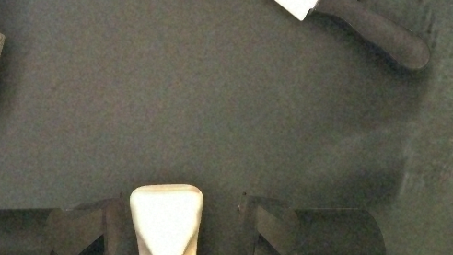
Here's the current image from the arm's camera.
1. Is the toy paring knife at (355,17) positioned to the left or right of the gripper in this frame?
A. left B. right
B
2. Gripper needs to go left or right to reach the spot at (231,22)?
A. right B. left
A
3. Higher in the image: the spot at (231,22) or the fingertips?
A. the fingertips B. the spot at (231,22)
B
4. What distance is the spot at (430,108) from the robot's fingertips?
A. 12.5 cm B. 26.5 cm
A
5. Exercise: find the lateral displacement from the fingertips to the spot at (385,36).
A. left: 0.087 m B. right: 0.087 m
B
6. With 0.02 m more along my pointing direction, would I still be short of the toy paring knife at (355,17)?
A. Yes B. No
A
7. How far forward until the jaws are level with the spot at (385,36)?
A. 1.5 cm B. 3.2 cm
B
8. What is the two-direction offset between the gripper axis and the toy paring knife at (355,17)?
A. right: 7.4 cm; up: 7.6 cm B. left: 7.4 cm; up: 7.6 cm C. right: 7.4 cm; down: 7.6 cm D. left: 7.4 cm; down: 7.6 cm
A
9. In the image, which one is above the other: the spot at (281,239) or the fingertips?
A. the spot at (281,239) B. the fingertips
B
